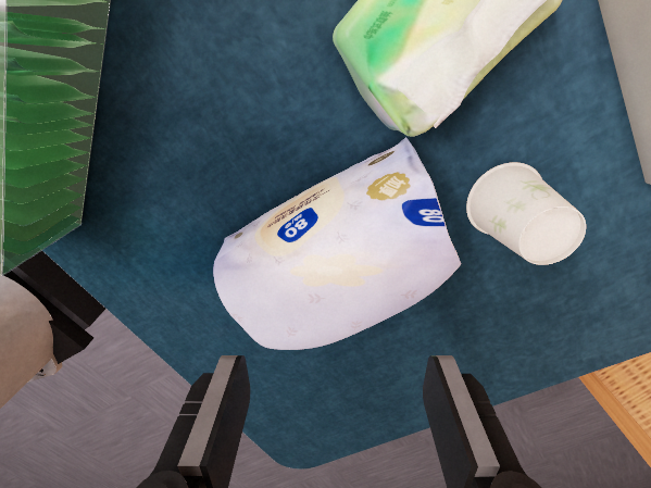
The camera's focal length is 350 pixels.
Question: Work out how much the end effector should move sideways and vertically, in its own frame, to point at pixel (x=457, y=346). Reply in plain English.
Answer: To line the gripper up with pixel (x=457, y=346) in its own frame, it should move 0.156 metres to the right and 0.222 metres down.

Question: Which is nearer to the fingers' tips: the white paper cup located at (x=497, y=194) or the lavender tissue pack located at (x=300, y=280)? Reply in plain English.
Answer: Comparing distances from the fingertips to the white paper cup and to the lavender tissue pack located at (x=300, y=280), the shorter one belongs to the lavender tissue pack.

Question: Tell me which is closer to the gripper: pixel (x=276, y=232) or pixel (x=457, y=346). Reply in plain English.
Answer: Comparing distances from the fingertips to pixel (x=276, y=232) and to pixel (x=457, y=346), the shorter one belongs to pixel (x=276, y=232).

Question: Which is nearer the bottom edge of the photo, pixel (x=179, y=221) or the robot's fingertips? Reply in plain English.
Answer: The robot's fingertips are nearer the bottom of the photo than pixel (x=179, y=221).

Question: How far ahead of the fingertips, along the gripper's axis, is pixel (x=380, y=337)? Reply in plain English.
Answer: The along-axis distance from the fingertips to pixel (x=380, y=337) works out to 0.246 metres.

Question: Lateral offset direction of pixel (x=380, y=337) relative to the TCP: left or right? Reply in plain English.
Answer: From the hand's current position, pixel (x=380, y=337) is to the right.

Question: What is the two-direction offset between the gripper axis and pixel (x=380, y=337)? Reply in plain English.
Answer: The in-plane displacement from the gripper axis to pixel (x=380, y=337) amounts to 0.058 metres to the right and 0.206 metres down.

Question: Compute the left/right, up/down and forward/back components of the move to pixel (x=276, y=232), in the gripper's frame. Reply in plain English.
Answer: In the end effector's own frame, reaching pixel (x=276, y=232) takes a move of 0.047 metres to the left, 0.030 metres down and 0.177 metres forward.

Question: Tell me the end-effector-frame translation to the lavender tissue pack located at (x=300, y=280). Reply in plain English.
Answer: The hand-frame displacement from the fingertips to the lavender tissue pack located at (x=300, y=280) is 0.026 metres to the left, 0.055 metres down and 0.143 metres forward.

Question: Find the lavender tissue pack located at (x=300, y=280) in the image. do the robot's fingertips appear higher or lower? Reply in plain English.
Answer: The robot's fingertips are lower in the image.

